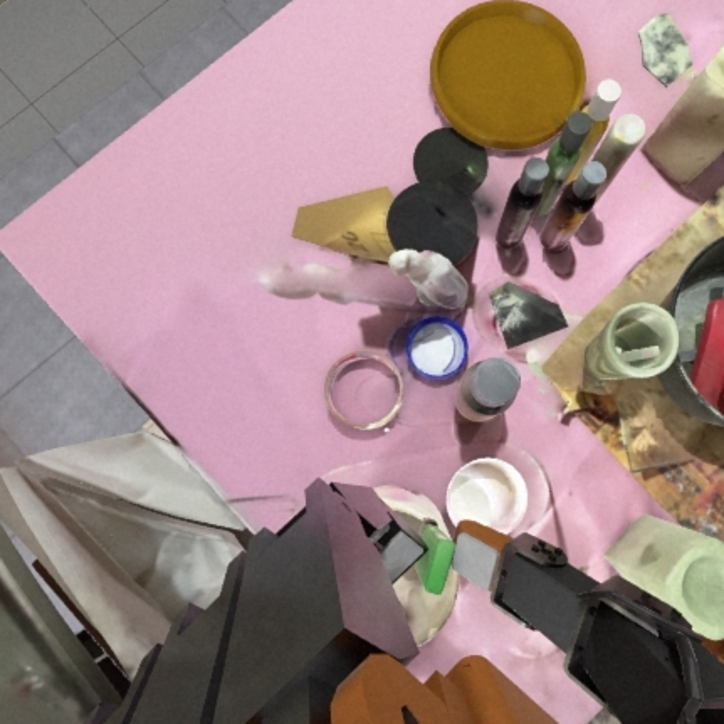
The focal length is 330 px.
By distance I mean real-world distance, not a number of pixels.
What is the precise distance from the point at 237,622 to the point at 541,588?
0.125m

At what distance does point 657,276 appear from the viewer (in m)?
0.380

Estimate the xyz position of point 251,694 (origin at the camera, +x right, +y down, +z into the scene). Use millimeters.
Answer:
(-19, 61, 53)

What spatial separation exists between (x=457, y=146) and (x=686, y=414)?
44.0cm

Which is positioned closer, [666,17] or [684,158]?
[684,158]

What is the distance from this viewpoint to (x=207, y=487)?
1.359ft

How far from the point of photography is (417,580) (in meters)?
0.327

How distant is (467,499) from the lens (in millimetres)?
341

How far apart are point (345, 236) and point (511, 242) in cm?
20.4

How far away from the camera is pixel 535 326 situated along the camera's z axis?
0.391m

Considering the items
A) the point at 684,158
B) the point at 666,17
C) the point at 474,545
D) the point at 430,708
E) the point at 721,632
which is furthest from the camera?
the point at 666,17

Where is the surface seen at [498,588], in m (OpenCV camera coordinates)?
(0.072, 0.118, 0.137)

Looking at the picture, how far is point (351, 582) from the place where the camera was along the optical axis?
66 mm

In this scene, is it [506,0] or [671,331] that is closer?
[671,331]

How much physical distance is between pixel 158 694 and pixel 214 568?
17.18 inches

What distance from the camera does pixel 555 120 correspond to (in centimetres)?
45.8

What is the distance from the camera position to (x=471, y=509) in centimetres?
33.7
